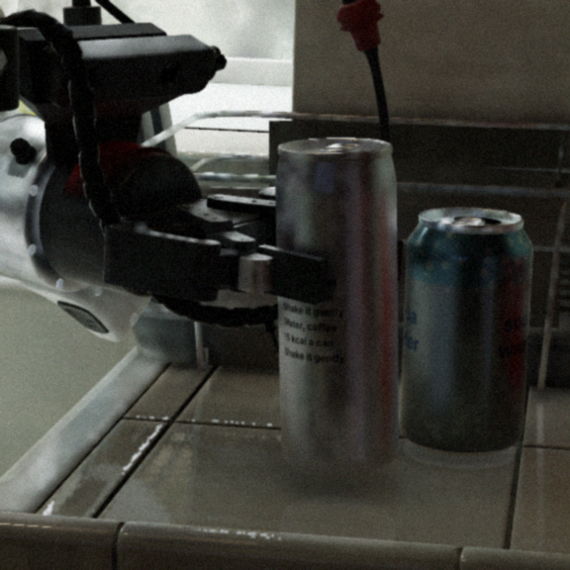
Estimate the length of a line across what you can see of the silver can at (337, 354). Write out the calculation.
Real span ≈ 16.1 cm
Edges: (335, 137), (339, 477)
Span in pixels = √((339 - 335)² + (477 - 137)²) = 340 px
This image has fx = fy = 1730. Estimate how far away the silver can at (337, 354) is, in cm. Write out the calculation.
Distance = focal length · real span / span in pixels = 1730 · 16.1 / 340 = 81.9 cm
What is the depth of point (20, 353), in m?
1.259
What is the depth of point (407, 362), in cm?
90.2
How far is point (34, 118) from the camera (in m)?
0.919
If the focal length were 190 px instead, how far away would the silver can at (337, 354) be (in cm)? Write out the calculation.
Distance = focal length · real span / span in pixels = 190 · 16.1 / 340 = 9.0 cm
